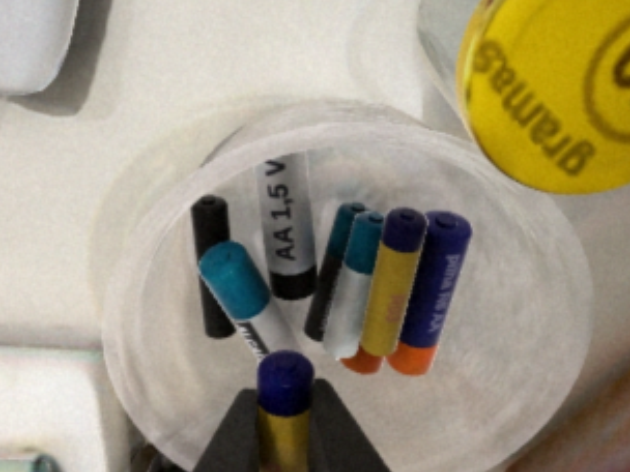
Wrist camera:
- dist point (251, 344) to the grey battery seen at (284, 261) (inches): 1
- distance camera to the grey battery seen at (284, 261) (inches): 6
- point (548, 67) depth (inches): 4
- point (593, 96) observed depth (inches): 4
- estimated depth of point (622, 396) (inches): 8
